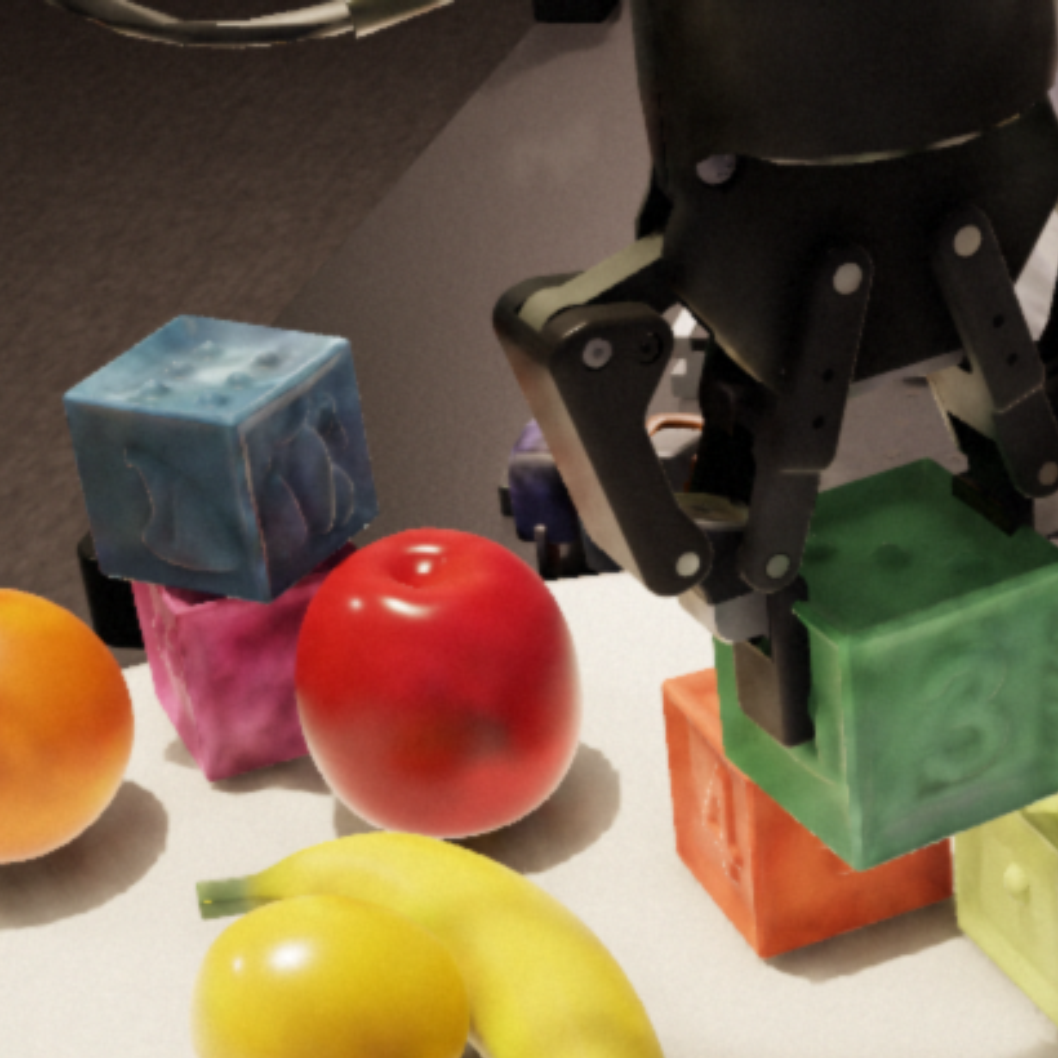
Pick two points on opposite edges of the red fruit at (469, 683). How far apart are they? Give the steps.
Actual size ~ 7.3 cm
Opposite edges: (294, 683), (583, 683)
Size in pixels = 583 - 294 = 289 px
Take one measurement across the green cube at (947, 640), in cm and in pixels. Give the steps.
Actual size ~ 7.4 cm
Opposite edges: (807, 829), (1032, 528)
Size in pixels = sqrt((1032 - 807)**2 + (829 - 528)**2) = 376 px
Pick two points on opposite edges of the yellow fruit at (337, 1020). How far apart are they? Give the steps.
Actual size ~ 6.1 cm
Opposite edges: (188, 1020), (469, 1020)
Size in pixels = 469 - 188 = 281 px
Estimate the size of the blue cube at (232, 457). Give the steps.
Actual size ~ 7.6 cm
Opposite edges: (80, 484), (366, 434)
Size in pixels = sqrt((366 - 80)**2 + (484 - 434)**2) = 290 px
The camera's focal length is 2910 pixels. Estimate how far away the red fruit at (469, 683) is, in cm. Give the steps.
Depth = focal length * actual size / size in pixels = 2910 * 7.3 / 289 = 73.5 cm
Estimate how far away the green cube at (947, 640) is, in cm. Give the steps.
Depth = focal length * actual size / size in pixels = 2910 * 7.4 / 376 = 57.3 cm
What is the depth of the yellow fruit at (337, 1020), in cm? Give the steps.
Depth = focal length * actual size / size in pixels = 2910 * 6.1 / 281 = 63.2 cm
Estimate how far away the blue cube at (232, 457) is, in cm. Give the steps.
Depth = focal length * actual size / size in pixels = 2910 * 7.6 / 290 = 76.3 cm
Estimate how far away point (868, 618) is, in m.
0.548
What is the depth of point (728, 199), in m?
0.502
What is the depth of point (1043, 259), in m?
1.070
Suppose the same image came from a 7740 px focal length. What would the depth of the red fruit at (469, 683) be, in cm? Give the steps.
Depth = focal length * actual size / size in pixels = 7740 * 7.3 / 289 = 195.5 cm
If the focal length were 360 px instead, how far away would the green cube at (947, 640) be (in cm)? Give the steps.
Depth = focal length * actual size / size in pixels = 360 * 7.4 / 376 = 7.1 cm
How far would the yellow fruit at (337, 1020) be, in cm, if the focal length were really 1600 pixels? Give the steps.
Depth = focal length * actual size / size in pixels = 1600 * 6.1 / 281 = 34.7 cm
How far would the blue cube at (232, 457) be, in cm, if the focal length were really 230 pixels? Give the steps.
Depth = focal length * actual size / size in pixels = 230 * 7.6 / 290 = 6.0 cm
